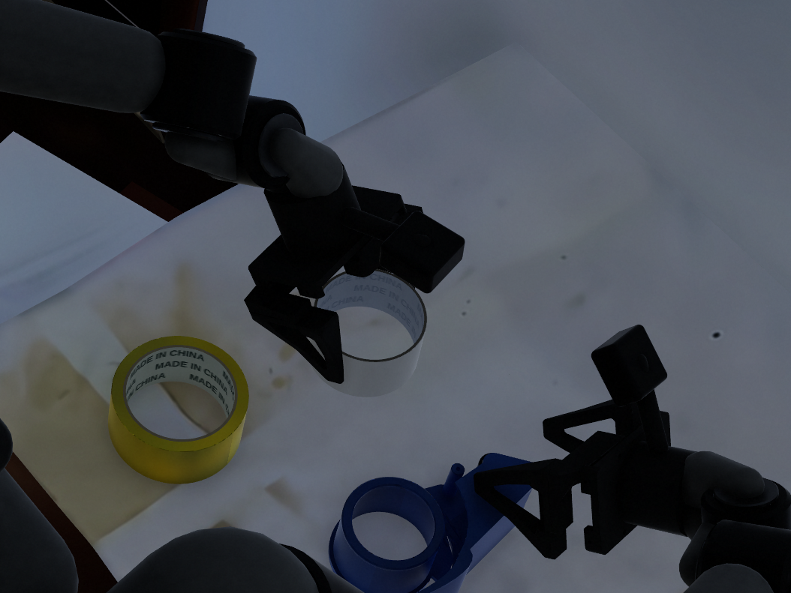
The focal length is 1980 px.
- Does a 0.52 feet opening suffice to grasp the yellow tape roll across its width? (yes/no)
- yes
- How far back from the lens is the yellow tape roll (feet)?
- 4.5 feet
